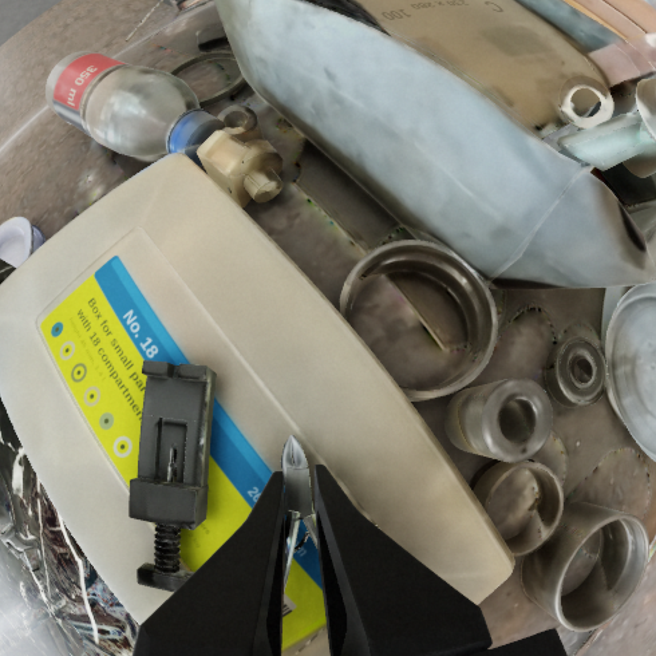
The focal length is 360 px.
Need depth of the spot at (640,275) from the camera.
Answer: Roughly 10.2 cm
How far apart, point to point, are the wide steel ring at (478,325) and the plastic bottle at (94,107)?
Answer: Roughly 26.2 cm
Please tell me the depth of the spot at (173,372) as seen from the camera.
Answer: Roughly 11.8 cm
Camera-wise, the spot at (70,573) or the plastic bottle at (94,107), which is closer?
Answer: The spot at (70,573)
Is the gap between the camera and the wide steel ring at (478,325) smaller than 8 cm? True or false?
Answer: False
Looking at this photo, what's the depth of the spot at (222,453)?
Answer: Roughly 12.3 cm
